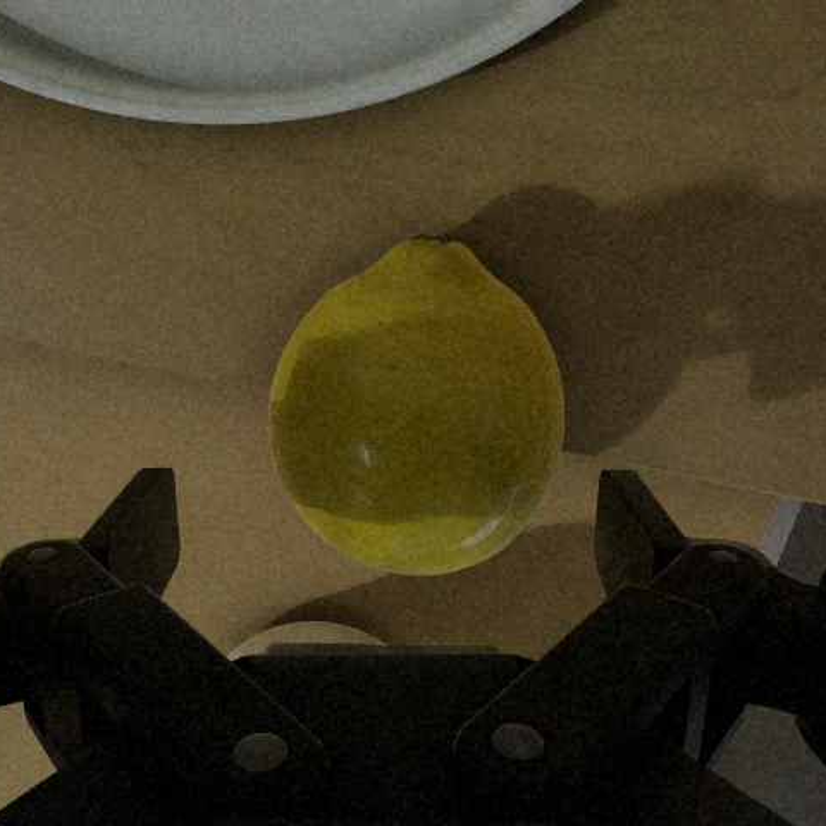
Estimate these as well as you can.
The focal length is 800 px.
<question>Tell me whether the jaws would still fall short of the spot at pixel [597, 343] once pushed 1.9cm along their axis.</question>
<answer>yes</answer>
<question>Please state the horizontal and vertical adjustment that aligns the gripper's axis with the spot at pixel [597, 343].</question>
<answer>right 5.5cm, then up 2.3cm</answer>
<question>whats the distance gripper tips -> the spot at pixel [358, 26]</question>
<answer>approx. 10.4cm</answer>
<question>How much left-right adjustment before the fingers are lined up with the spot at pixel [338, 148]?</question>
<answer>left 1.2cm</answer>
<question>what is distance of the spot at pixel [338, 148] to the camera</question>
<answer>approx. 19.6cm</answer>
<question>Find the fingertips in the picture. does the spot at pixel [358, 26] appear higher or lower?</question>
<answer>higher</answer>
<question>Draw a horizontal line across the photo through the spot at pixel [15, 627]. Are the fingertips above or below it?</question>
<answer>above</answer>
